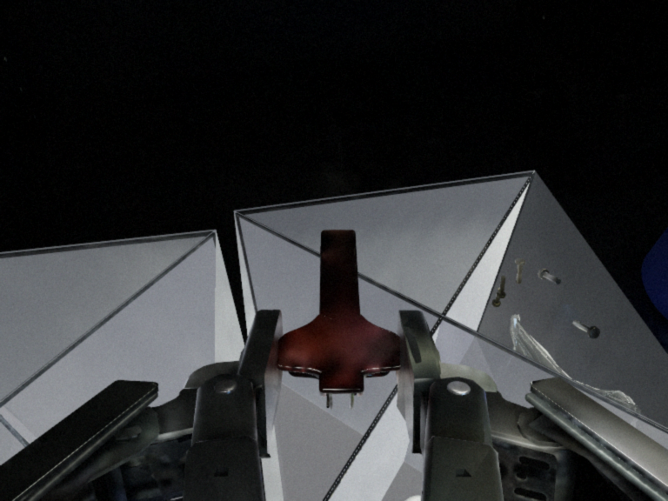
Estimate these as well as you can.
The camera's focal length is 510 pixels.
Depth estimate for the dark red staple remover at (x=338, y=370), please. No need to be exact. 14 centimeters
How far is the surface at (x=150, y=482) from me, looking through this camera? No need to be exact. 10 centimeters
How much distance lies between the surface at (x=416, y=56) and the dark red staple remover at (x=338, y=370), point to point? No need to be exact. 59 centimeters
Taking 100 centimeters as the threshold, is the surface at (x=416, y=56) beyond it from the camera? no
